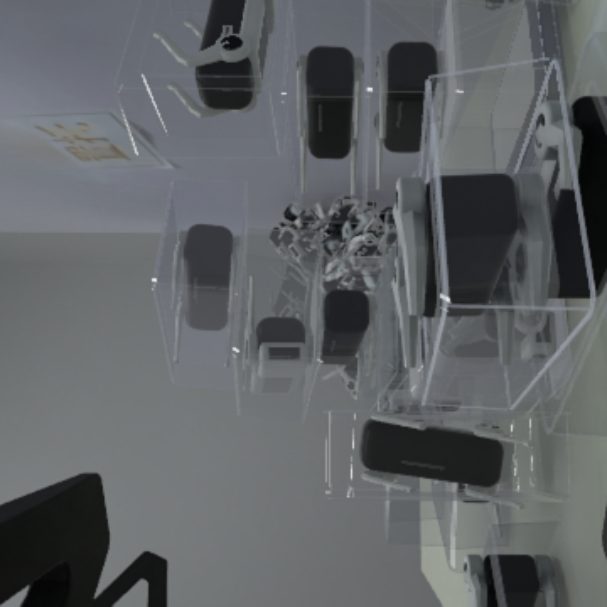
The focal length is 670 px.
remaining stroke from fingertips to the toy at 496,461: 11.2 inches
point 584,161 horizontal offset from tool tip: right 3.7 inches
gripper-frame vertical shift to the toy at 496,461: down 6.8 inches
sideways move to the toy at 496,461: right 3.6 inches
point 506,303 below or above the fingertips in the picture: above
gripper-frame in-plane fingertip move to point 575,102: right 3.6 inches, then up 2.1 inches
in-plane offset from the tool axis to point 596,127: right 3.8 inches, then up 1.8 inches
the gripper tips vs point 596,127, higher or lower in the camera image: lower
